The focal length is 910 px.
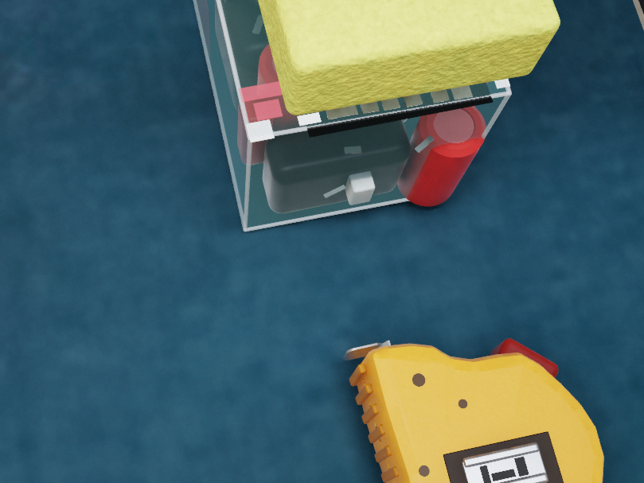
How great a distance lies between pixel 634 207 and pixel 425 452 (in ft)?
0.456

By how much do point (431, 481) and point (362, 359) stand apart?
0.060 meters

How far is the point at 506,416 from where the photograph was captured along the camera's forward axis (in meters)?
0.280

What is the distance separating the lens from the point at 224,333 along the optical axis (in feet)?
1.046

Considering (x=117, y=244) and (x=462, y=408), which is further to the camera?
(x=117, y=244)

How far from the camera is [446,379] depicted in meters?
0.282

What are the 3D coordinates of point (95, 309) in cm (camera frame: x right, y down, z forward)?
(-7.9, 2.4, 31.7)

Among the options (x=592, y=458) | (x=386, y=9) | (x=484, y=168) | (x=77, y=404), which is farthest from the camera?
(x=484, y=168)

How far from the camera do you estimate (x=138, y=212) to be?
0.330 meters

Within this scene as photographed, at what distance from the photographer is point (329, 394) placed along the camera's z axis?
31.5cm

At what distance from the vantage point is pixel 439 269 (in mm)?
334

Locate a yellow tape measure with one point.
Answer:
(547, 462)

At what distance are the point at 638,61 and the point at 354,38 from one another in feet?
0.640

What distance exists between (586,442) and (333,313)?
9.5cm

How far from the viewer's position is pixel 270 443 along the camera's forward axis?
0.308 meters

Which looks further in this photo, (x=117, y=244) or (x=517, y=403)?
(x=117, y=244)

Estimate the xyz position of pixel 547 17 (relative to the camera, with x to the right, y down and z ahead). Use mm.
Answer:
(56, -56, 229)

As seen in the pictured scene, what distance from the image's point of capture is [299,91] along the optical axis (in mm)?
227
